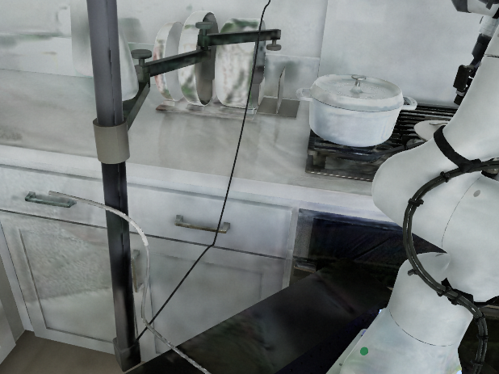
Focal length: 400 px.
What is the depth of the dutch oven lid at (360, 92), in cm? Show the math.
Actual size ~ 23.0 cm
Edge pixels: (311, 86), (403, 99)
Apparent size = sqrt((403 - 311)**2 + (99 - 86)**2) = 93 px
Depth = focal length * actual size / apparent size = 400 * 23.0 / 93 = 98.9 cm
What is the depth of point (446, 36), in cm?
129.5
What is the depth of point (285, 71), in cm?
146.1
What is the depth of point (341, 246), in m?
1.011
